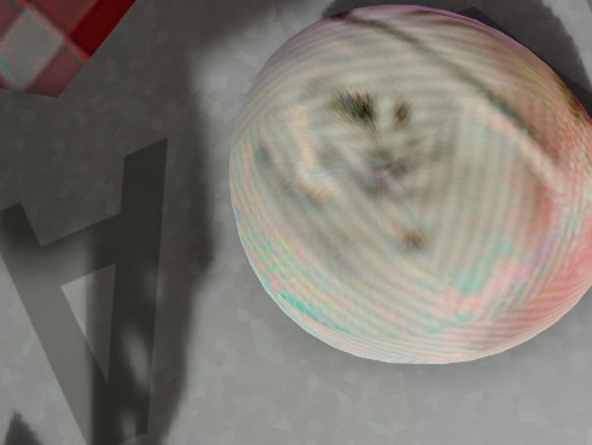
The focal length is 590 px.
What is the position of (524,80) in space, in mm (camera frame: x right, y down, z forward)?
(32, -20, 78)

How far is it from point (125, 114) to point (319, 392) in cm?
8.4

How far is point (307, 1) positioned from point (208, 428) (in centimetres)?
9.9

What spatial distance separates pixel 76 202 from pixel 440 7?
0.329 feet

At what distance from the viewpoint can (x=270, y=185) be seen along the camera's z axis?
8.6 centimetres

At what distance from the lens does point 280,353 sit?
0.429 ft

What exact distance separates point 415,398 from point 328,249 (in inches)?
2.02

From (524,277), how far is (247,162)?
44mm

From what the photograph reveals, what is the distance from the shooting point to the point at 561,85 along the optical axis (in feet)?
0.272

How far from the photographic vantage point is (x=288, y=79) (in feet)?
0.288

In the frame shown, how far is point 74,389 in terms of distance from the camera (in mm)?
151

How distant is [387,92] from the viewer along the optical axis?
80 mm

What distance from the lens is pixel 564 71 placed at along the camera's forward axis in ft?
0.366

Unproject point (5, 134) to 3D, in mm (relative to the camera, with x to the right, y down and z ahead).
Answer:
(-74, -23, 171)

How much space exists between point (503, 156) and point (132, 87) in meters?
0.110

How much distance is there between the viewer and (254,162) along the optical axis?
3.51 inches

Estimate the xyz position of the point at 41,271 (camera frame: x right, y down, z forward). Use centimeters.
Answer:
(-6.0, 1.2, 16.0)

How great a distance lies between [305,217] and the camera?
3.28 inches
